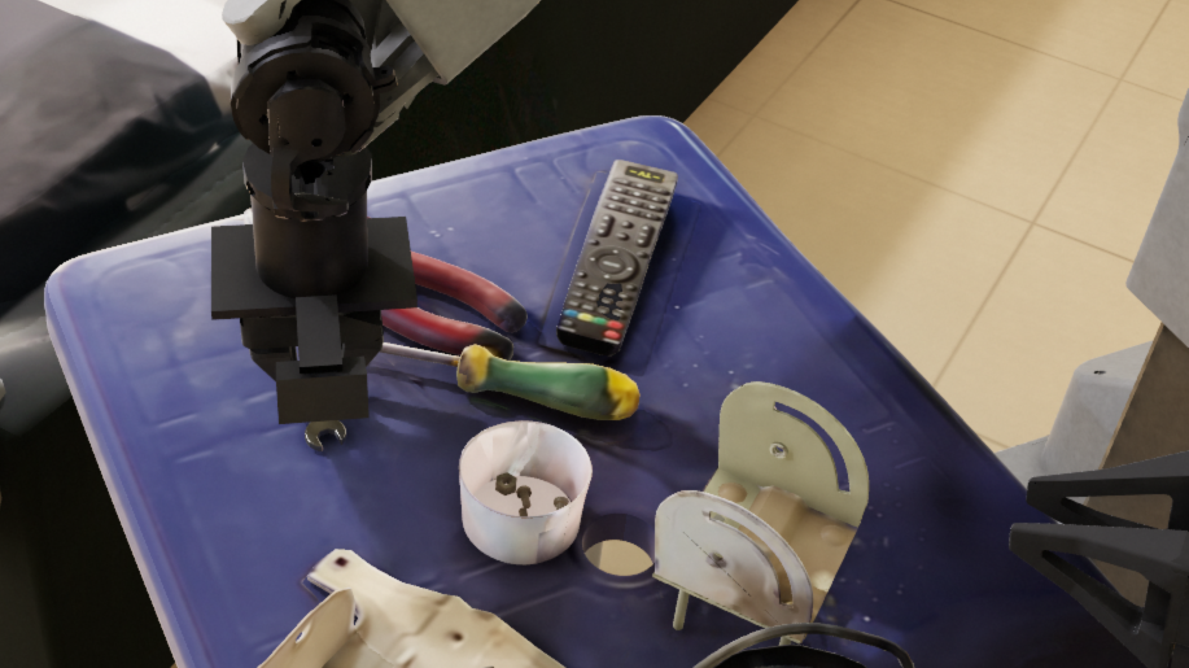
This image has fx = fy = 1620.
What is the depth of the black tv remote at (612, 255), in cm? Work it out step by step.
Physical size ≈ 4.2 cm
Edge pixels: (583, 246), (648, 268)
Apparent size = sqrt((648 - 583)^2 + (268 - 246)^2) = 69 px
Distance = focal length * physical size / apparent size = 1620 * 4.2 / 69 = 98.6 cm
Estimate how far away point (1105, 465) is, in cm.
112.4
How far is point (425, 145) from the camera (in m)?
1.582
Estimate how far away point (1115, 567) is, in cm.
113.9
